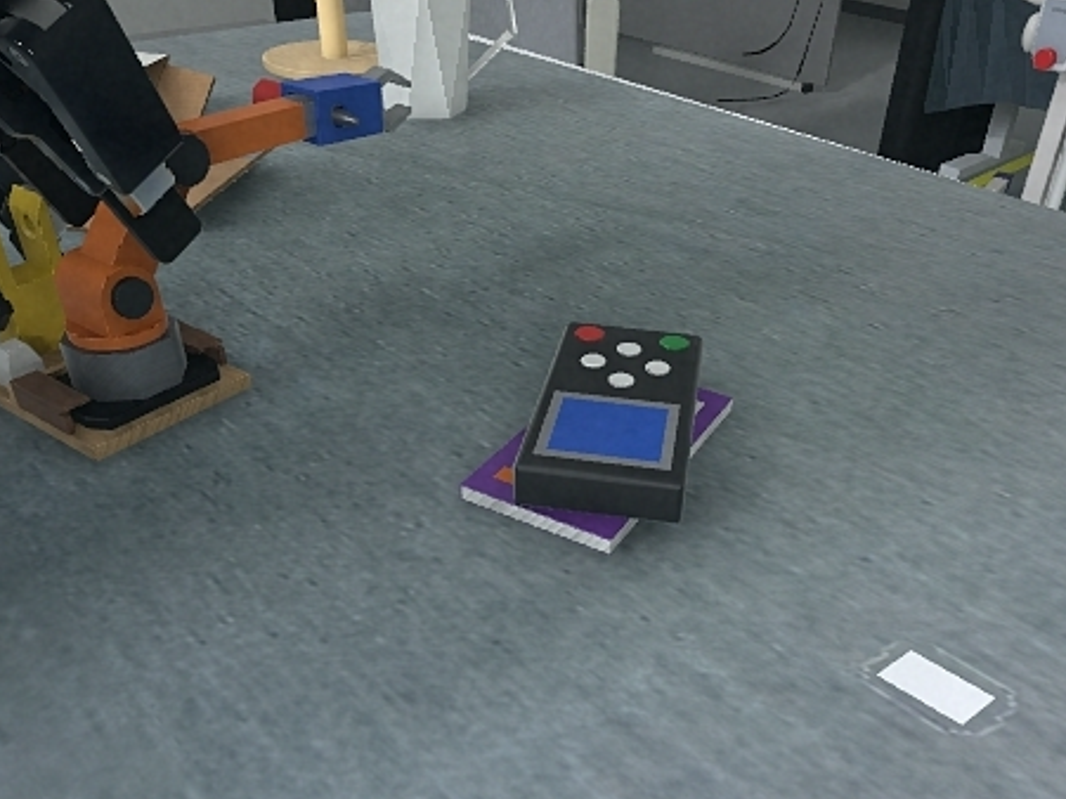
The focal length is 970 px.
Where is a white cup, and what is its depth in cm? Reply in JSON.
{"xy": [433, 34], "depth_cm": 69.2}
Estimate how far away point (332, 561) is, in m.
0.326
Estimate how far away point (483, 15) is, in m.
1.721
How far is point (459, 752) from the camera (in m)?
0.266
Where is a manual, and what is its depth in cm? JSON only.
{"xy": [587, 528], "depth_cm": 33.6}
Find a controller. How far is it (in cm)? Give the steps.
Location: (608, 429)
Endpoints: (534, 411), (691, 430)
Size in pixels = sqrt((691 - 534)^2 + (430 - 411)^2) = 158 px
Real size: about 5.8 cm
Distance from the camera = focal length * real size / size in pixels = 970 * 5.8 / 158 = 35.6 cm
